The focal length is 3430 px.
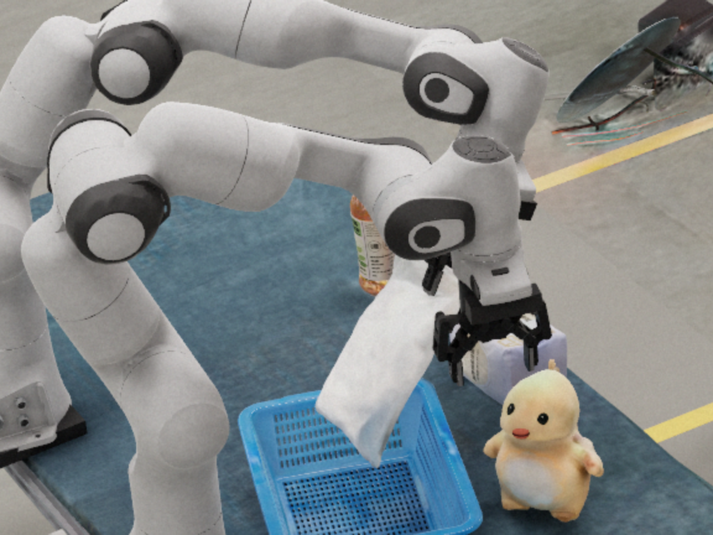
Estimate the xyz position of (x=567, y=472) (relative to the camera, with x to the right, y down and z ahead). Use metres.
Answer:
(0.274, 0.266, 4.448)

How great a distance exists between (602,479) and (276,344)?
0.568 m

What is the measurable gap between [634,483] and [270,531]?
52.1cm

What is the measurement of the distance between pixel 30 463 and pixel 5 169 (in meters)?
0.429

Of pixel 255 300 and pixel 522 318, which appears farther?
pixel 255 300

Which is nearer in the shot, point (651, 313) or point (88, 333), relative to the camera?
point (88, 333)

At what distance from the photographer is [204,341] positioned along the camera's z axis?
16.100 ft

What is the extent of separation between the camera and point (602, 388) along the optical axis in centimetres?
599.1

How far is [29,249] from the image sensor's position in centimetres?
402.5

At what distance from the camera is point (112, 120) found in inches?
158.94

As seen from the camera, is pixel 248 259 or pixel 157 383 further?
pixel 248 259

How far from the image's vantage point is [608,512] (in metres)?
4.517

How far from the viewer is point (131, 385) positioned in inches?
164.23

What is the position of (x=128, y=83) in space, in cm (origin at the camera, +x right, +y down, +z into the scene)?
(-29.0, -23.3, 435.7)

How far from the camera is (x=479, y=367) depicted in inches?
184.21

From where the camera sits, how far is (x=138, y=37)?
14.275 ft

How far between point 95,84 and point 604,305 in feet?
6.564
